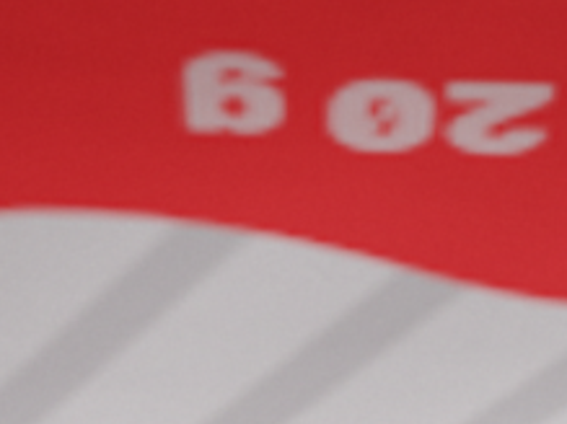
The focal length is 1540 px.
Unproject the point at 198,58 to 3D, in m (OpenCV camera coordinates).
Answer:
(-0.003, -0.006, 0.057)

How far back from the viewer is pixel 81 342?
71 millimetres

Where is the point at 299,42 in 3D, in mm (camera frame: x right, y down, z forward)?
(1, -6, 57)

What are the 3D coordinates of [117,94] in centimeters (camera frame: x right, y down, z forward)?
(-0.6, -0.4, 5.9)

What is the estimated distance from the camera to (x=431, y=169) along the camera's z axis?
6.1 cm

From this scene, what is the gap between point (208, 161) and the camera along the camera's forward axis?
6.1cm

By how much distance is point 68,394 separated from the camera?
0.244 ft

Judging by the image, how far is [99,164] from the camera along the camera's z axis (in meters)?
0.06

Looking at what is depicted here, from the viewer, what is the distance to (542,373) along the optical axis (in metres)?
0.07

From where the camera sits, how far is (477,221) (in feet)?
0.21

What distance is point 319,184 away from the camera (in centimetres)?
6.2

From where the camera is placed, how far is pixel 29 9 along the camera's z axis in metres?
0.06
